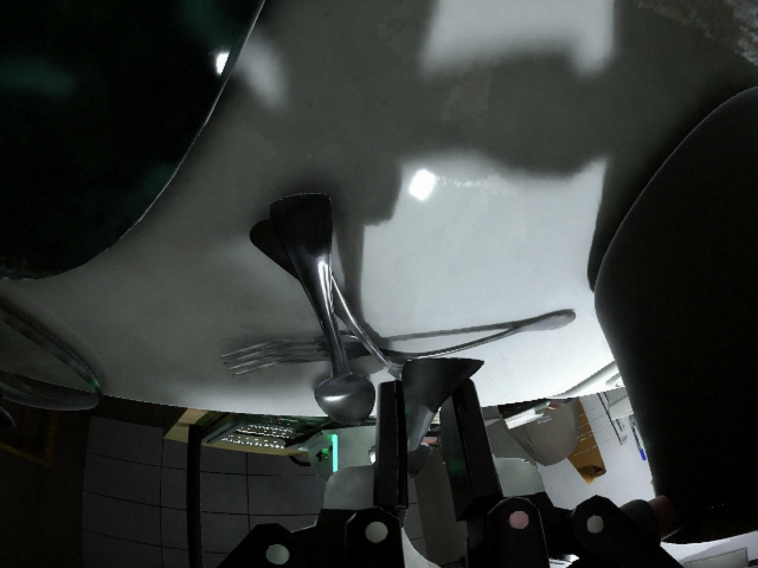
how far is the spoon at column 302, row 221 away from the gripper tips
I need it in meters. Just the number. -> 0.064
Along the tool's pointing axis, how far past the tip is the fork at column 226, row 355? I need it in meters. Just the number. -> 0.039
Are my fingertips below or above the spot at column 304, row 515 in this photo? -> above
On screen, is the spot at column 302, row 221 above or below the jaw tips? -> above
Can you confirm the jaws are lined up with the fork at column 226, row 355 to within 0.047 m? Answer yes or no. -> no
